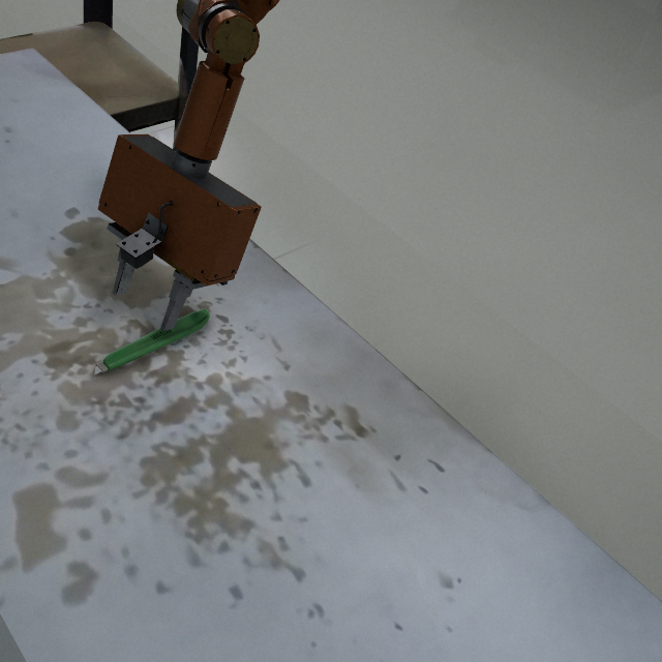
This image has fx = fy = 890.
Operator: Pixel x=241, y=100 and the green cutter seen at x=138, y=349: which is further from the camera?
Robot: Pixel x=241, y=100
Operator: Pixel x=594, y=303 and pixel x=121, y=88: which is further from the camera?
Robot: Pixel x=594, y=303
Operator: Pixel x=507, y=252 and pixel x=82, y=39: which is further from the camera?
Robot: Pixel x=507, y=252
